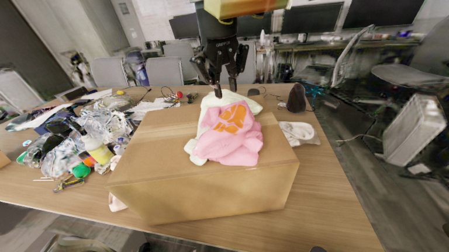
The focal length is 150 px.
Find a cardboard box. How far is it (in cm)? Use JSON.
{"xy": [173, 179], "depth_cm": 33.7}
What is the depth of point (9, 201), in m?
0.621
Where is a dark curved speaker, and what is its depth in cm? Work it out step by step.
Pixel: (293, 100)
Edge pixels: (294, 113), (301, 85)
Apparent span = √((301 - 294)² + (113 - 85)²) = 29 px
Real span ≈ 17.1 cm
Depth = focal length · real span / apparent span = 150 · 17.1 / 29 = 88.4 cm
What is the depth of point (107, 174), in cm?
68.0
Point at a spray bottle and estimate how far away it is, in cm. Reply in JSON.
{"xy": [93, 147], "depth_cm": 65.6}
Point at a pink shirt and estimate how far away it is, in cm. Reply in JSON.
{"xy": [231, 128], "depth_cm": 33.5}
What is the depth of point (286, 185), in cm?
39.2
